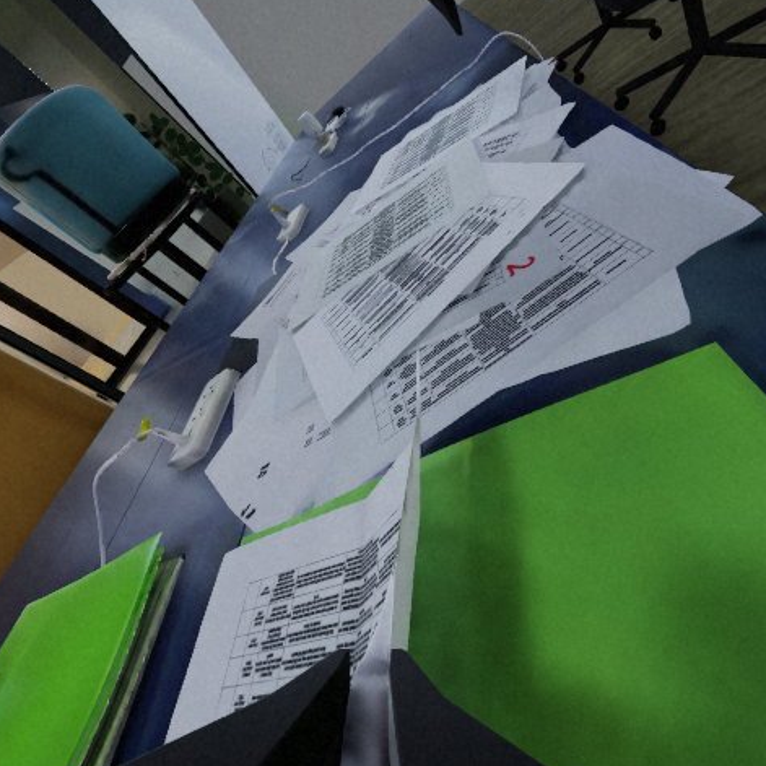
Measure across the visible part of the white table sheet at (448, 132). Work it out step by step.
Physical span ≈ 32.6 cm
Edges: (359, 195), (521, 83)
Span in pixels = √((521 − 359)² + (195 − 83)²) = 197 px
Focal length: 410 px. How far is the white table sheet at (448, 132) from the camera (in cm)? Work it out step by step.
Depth = focal length × physical span / span in pixels = 410 × 32.6 / 197 = 67.8 cm
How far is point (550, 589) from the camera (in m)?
0.184
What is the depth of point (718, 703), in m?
0.134
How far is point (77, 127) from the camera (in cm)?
125.5
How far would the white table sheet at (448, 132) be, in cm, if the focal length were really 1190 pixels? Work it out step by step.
Depth = focal length × physical span / span in pixels = 1190 × 32.6 / 197 = 196.9 cm
